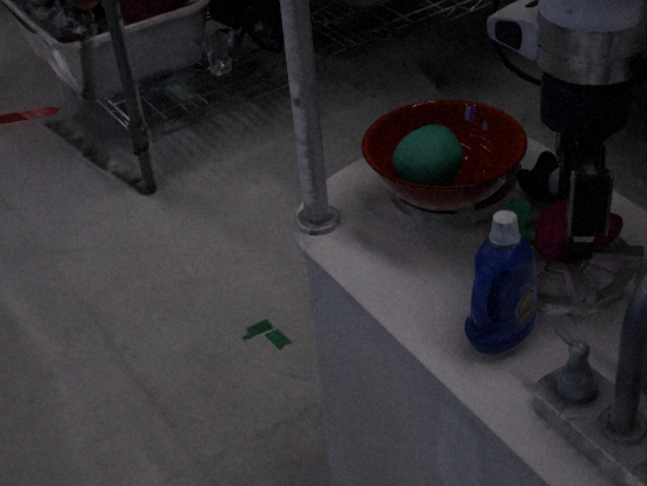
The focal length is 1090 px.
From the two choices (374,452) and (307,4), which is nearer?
(307,4)

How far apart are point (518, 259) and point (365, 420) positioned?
308 millimetres

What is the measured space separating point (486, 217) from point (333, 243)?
6.06 inches

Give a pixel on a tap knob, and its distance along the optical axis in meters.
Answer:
[572, 372], 0.839 meters

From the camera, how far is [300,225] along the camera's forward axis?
3.554 ft

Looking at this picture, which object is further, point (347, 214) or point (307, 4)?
point (347, 214)

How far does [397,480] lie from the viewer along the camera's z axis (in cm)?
109.7

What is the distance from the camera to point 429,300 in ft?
3.243

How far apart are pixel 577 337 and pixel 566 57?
0.806 feet

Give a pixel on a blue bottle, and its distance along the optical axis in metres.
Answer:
(512, 304), 0.892 metres

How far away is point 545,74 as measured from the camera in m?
0.882

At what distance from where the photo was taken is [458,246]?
104.7 cm

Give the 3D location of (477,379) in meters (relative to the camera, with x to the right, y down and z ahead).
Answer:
(0.127, 0.113, 0.905)

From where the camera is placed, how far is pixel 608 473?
31.96 inches

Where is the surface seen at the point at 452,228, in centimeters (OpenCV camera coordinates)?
(12.6, -1.4, 107.0)

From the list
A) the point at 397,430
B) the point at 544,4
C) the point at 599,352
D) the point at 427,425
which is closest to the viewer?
the point at 544,4

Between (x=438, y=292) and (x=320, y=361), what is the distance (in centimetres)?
20.8

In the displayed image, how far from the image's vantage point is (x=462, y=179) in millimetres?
1087

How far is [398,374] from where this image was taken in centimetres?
99.3
